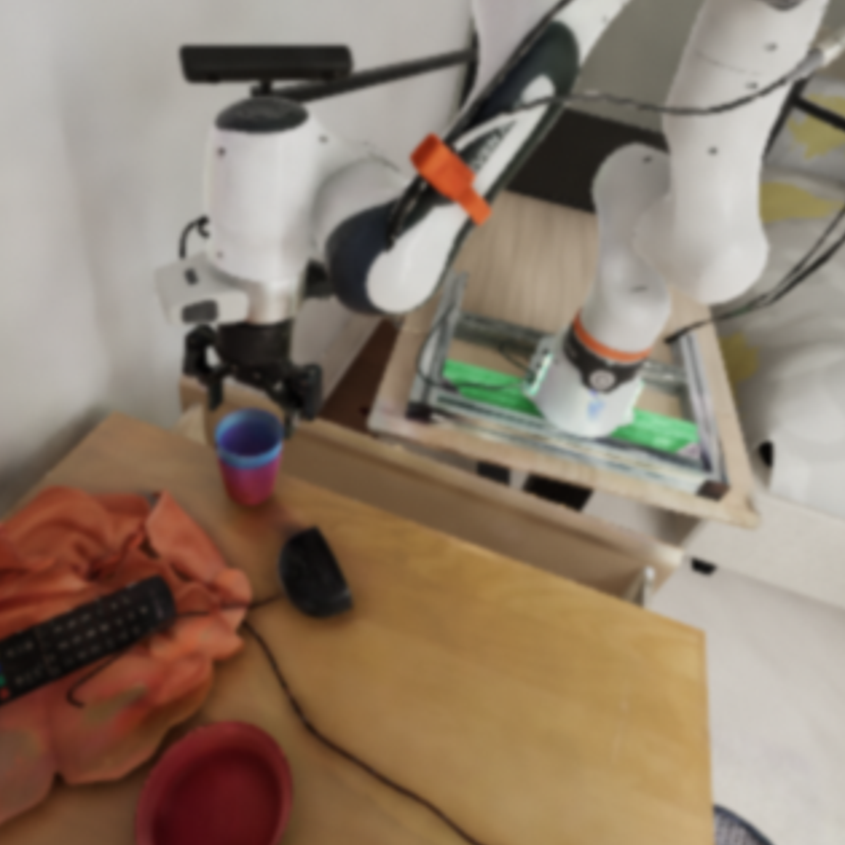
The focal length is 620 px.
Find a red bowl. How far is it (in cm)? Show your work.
Pixel: (215, 795)
Edge pixels: (136, 808), (291, 808)
Size in pixels = 291 - 136 = 155 px
Physical size ~ 12.0 cm
Distance from the camera = focal length * physical size / size in pixels = 620 * 12.0 / 155 = 48.0 cm
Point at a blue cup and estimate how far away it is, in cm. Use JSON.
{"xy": [250, 438], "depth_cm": 75.9}
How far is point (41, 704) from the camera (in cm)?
52.3
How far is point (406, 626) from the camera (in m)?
0.68
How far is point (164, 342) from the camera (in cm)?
97.1
